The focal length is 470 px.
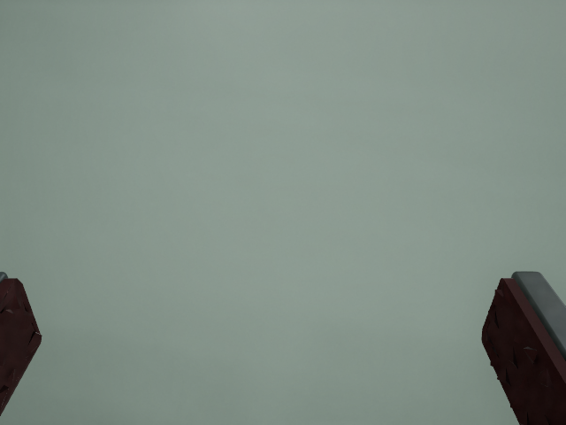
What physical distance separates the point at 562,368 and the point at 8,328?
90mm

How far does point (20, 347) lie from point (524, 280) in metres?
0.092

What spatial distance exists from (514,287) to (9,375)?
0.090 meters

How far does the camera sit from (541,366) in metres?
0.072

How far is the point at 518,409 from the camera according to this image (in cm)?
7.9

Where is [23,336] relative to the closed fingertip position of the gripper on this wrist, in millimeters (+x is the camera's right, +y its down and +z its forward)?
(-44, 5, -3)

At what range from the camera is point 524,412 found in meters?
0.077

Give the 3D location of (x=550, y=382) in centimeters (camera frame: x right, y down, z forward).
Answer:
(3.9, 2.5, 6.9)

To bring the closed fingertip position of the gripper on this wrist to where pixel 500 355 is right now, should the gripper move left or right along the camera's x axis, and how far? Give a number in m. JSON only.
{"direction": "right", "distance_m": 0.044}

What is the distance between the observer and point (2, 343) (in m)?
0.080

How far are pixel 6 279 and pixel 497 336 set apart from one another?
90 mm

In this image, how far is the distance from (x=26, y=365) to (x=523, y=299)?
0.091 metres

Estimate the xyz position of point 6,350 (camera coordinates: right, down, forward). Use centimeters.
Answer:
(-4.8, 2.4, 8.2)

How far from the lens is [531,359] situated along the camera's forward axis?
0.241 feet

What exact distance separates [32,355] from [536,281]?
0.095 meters

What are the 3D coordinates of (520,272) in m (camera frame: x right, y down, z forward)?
(0.043, 0.011, 0.086)

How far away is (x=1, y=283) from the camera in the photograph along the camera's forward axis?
0.084m

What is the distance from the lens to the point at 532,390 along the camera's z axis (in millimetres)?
75

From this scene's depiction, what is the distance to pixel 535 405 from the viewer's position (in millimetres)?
74

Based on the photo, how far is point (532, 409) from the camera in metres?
0.074

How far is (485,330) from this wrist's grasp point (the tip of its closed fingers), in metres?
0.044
